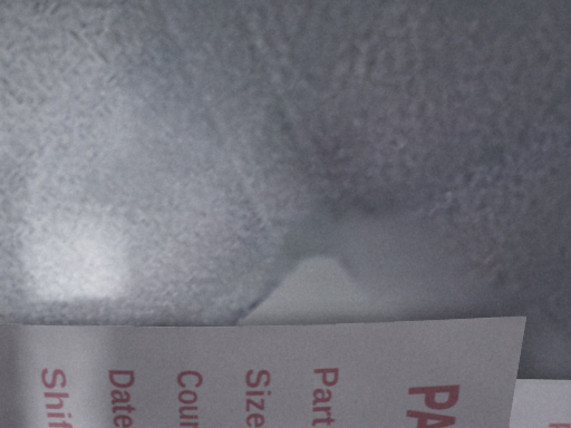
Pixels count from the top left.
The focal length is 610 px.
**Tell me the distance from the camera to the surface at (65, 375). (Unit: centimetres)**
10

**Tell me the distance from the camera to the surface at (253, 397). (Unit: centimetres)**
10

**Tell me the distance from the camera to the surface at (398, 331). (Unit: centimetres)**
10

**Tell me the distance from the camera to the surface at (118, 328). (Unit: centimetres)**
9

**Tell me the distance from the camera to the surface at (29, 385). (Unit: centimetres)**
10

